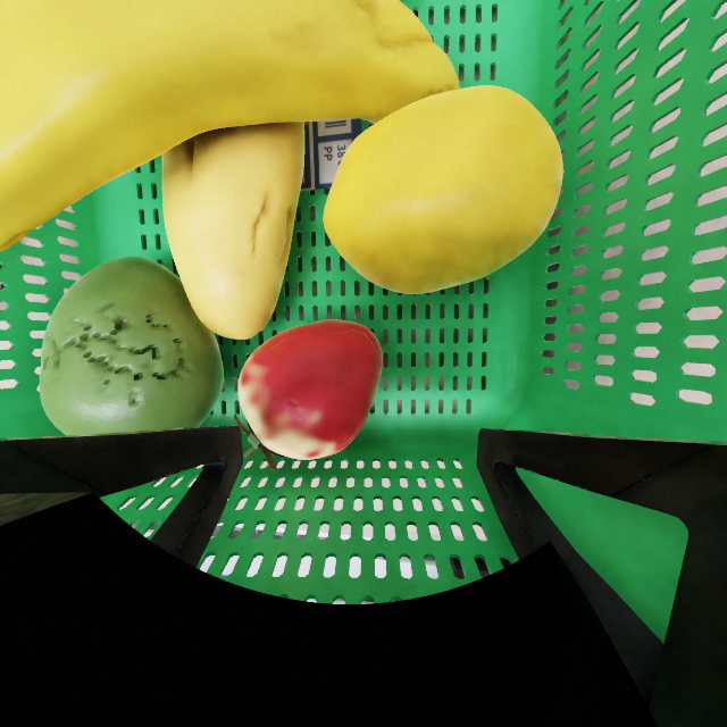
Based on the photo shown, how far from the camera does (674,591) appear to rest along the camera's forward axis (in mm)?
67

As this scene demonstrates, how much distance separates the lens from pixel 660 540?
0.074m

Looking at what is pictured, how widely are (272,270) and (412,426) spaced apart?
0.322 ft

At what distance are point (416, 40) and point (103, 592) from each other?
15.1 cm

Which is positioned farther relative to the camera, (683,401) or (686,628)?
(683,401)

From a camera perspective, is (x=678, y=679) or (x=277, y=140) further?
(x=277, y=140)

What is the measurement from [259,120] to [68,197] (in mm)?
58

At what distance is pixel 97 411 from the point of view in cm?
9.2

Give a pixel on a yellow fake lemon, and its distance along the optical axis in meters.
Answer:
(448,151), 0.078 meters

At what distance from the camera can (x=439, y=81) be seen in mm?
105

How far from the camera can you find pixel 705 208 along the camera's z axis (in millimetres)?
73

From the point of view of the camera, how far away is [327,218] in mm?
103

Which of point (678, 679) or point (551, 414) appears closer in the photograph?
point (678, 679)

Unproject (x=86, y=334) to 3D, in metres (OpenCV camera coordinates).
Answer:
(-0.091, -0.009, 0.094)

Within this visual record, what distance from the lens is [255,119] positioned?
0.294 ft

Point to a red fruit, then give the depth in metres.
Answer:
(316,411), 0.098 metres

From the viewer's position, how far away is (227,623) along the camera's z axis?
1.4cm

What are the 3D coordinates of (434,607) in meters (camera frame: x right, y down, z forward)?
(0.003, 0.012, 0.014)

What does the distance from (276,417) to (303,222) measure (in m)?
0.095
